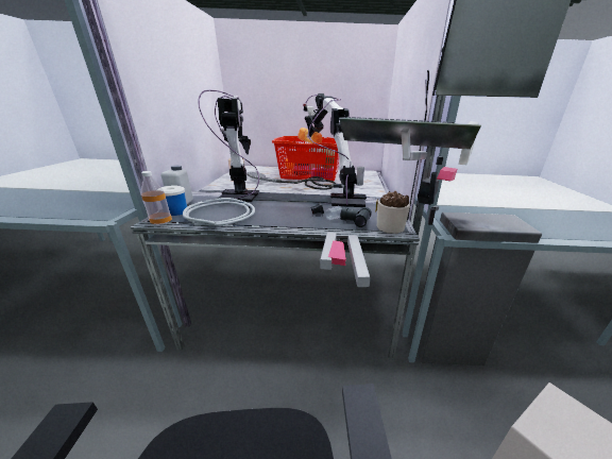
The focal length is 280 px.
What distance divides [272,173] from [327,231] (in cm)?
106.5

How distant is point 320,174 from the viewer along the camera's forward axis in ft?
6.312

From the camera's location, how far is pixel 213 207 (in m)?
1.471

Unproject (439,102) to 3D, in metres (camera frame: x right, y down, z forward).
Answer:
(0.523, -0.493, 1.091)

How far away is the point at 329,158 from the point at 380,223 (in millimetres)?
827

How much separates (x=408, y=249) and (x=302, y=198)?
0.681 metres

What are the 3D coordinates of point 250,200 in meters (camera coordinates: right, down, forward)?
(-0.290, -0.151, 1.549)

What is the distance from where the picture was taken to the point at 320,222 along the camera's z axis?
1281 mm

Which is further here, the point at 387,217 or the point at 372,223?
the point at 372,223

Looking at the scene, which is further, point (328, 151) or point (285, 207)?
point (328, 151)

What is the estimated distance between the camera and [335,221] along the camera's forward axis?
1291mm

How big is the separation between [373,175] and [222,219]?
123.3 centimetres

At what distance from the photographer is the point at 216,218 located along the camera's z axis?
133.8 centimetres

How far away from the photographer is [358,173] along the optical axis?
5.958 feet

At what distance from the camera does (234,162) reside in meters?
1.570

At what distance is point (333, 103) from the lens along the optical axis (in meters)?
1.621
